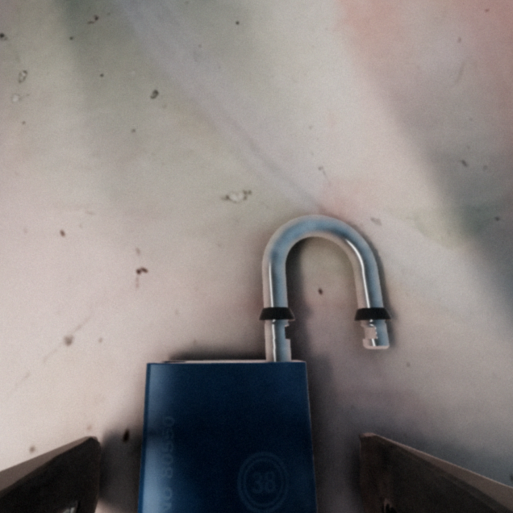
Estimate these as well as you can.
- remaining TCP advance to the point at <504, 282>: 0.6 inches
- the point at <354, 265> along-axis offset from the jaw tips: 0.6 inches
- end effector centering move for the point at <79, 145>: 1.9 inches to the left; 3.3 inches up
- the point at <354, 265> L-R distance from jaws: 1.4 inches to the right
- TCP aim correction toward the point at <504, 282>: 3.0 inches to the right; 1.6 inches up
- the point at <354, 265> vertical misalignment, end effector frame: 1.8 inches up
